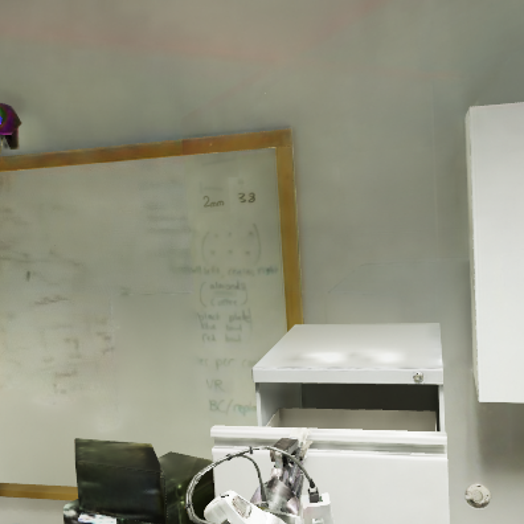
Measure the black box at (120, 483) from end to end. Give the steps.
True span ~ 20.8 cm
Endpoints: (118, 517), (124, 441)
Span in the image = sqrt((124 - 118)**2 + (517 - 441)**2) = 76 px
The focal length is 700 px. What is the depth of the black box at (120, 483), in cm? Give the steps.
Depth = focal length * true span / span in the image = 700 * 20.8 / 76 = 191.6 cm
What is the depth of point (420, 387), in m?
1.821
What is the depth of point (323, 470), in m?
1.124
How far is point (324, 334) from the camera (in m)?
1.740
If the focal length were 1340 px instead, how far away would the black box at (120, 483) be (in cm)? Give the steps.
Depth = focal length * true span / span in the image = 1340 * 20.8 / 76 = 366.7 cm
